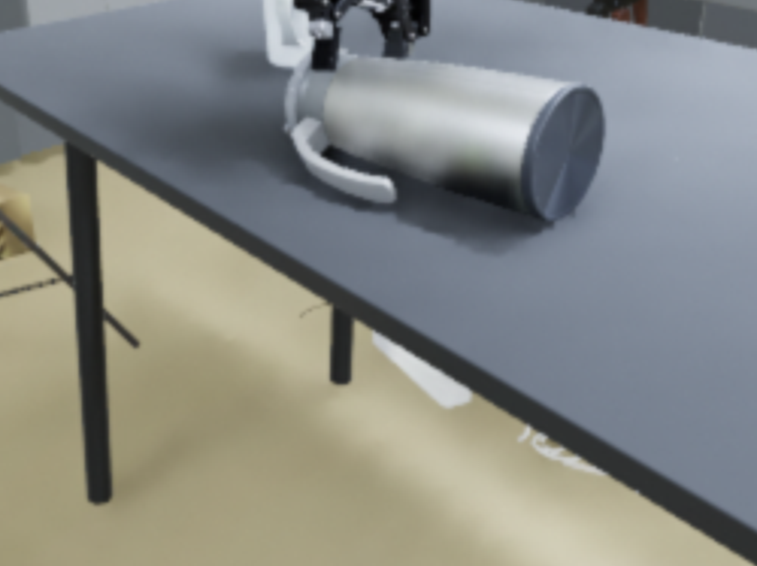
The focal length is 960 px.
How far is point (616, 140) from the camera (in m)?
0.82
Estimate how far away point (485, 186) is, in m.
0.67
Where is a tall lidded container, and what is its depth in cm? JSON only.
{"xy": [452, 149], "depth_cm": 67.6}
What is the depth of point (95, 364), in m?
1.31
